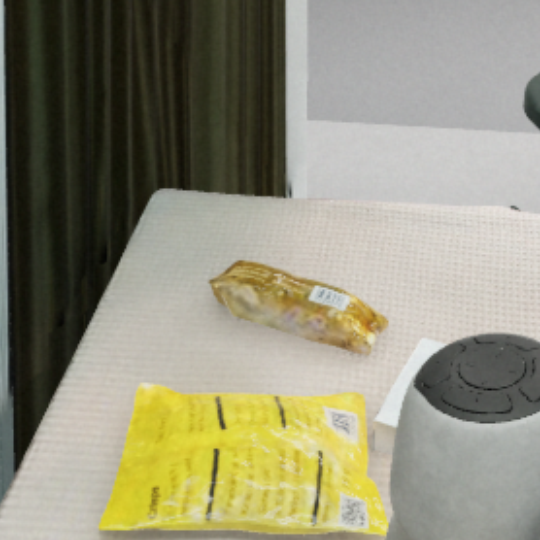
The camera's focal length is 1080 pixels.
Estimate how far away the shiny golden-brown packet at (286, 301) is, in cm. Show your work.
True size ~ 19.1 cm
Endpoints: (212, 277), (380, 332)
Apparent size = sqrt((380 - 212)**2 + (332 - 277)**2) = 177 px
Depth = focal length * true size / apparent size = 1080 * 19.1 / 177 = 116.5 cm
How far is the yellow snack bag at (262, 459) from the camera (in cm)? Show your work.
True size ~ 21.4 cm
Endpoints: (122, 456), (366, 462)
Apparent size = sqrt((366 - 122)**2 + (462 - 456)**2) = 244 px
Depth = focal length * true size / apparent size = 1080 * 21.4 / 244 = 94.7 cm
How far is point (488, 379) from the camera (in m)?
0.50
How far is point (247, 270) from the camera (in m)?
1.15
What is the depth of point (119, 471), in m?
0.93
